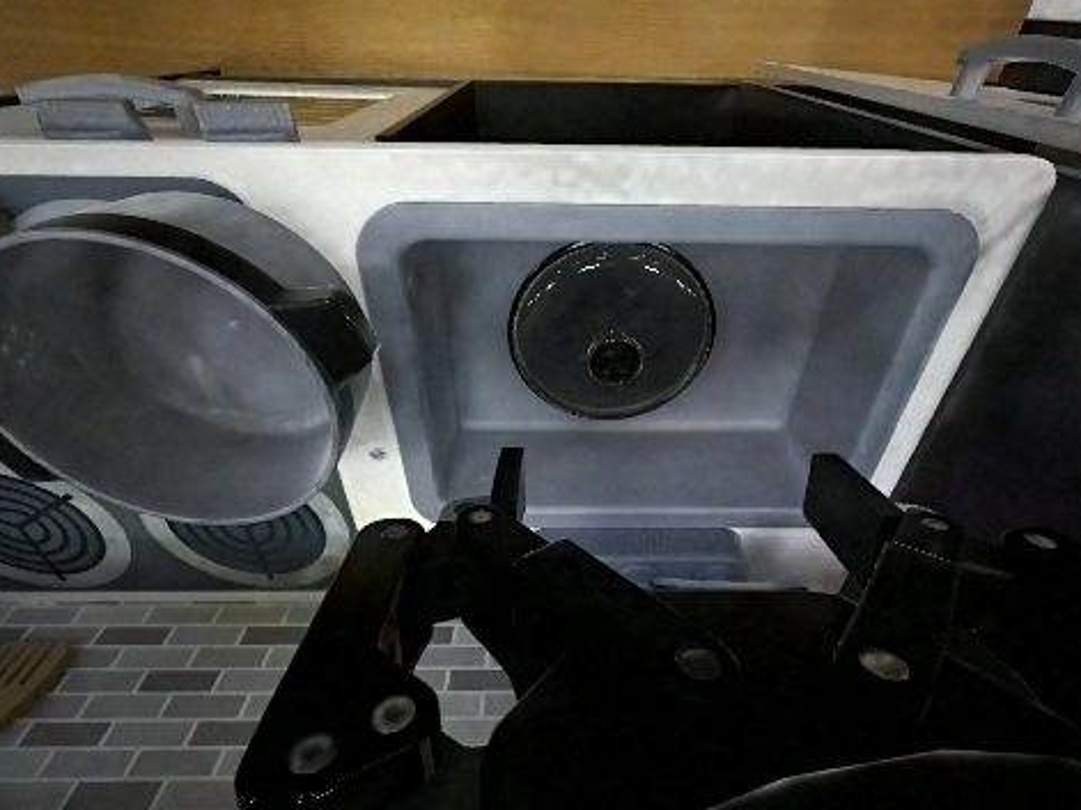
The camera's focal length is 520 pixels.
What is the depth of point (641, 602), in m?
0.083
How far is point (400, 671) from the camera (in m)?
0.075
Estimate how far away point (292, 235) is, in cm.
19.8
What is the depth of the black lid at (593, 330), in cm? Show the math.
Real size: about 12.1 cm
Edge pixels: (507, 328), (715, 334)
Size in the image = sqrt((715 - 507)^2 + (334 - 328)^2) = 208 px
Depth = focal length * real size / size in the image = 520 * 12.1 / 208 = 30.2 cm
